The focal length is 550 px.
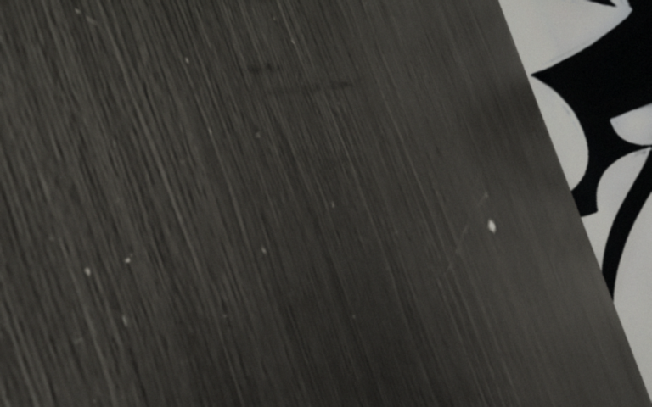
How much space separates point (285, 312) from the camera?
23.6 cm

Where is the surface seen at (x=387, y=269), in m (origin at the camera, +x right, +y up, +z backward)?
(0.031, -0.033, -0.277)

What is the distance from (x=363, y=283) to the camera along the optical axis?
266 mm

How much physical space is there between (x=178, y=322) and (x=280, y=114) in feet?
0.358

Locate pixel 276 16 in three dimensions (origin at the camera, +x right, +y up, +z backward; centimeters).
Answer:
(-2.5, 9.4, -27.7)

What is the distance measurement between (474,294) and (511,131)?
0.132 meters

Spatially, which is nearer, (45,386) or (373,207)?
(45,386)

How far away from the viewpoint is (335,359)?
24.5cm

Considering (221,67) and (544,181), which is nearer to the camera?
(221,67)

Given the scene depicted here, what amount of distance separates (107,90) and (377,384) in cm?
17.3

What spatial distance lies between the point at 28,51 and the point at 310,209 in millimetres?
130

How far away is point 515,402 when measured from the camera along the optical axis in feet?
1.015

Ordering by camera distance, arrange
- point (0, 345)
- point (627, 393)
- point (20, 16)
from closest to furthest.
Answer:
1. point (0, 345)
2. point (20, 16)
3. point (627, 393)

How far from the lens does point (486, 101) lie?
0.373 m

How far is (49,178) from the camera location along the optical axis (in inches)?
7.61

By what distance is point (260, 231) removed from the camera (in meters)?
0.239

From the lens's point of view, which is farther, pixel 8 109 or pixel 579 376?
pixel 579 376

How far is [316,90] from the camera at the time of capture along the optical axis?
0.919 feet

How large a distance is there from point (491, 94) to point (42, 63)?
28.3 centimetres

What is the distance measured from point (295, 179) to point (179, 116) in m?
0.060

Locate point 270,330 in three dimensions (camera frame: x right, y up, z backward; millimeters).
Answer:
(-23, -53, -229)

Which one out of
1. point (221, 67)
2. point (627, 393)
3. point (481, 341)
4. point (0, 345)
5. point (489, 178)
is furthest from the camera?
point (627, 393)

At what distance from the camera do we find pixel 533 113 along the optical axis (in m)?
0.408
